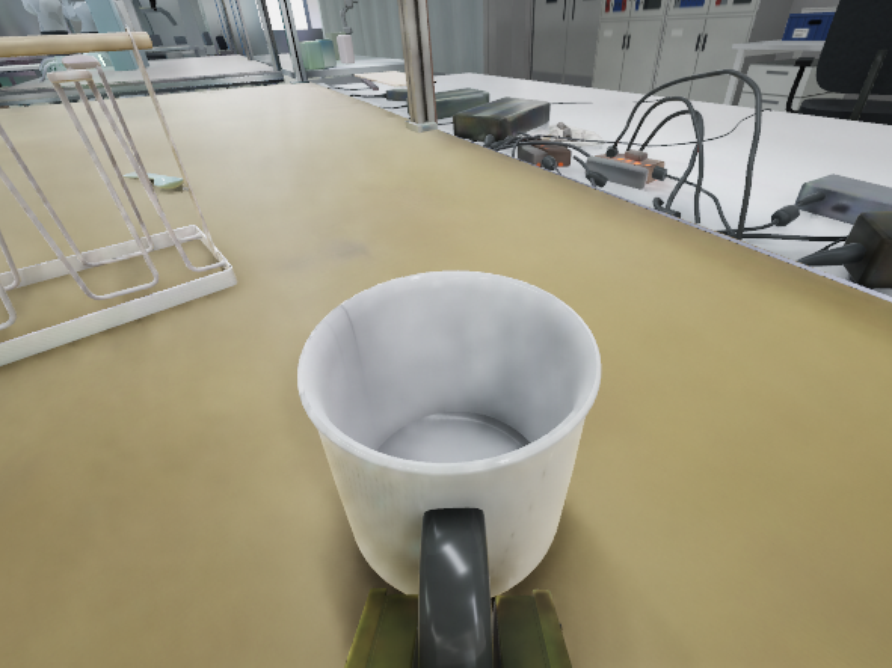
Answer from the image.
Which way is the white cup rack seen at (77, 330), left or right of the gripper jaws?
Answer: left
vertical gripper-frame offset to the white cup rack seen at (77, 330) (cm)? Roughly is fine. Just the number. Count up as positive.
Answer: 8
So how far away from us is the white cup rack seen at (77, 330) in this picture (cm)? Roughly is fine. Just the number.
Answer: 29
